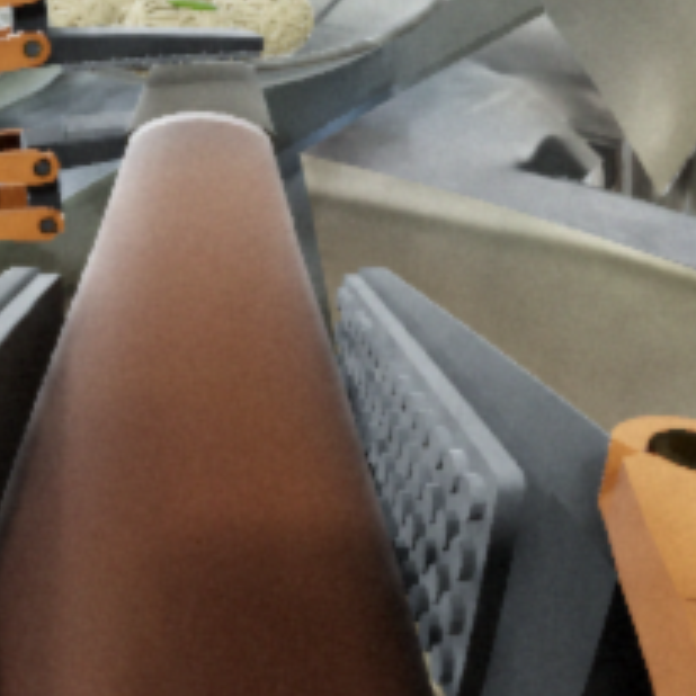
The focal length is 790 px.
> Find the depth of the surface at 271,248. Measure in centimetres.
Maybe 11.5 cm.
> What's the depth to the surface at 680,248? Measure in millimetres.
278 mm from the camera.
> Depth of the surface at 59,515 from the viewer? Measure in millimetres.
61 mm or so.
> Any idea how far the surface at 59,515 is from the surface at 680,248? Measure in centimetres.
I'd say 26.8 cm.
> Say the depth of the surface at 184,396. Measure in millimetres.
It's 75 mm away.
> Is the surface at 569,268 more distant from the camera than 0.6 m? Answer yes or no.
no
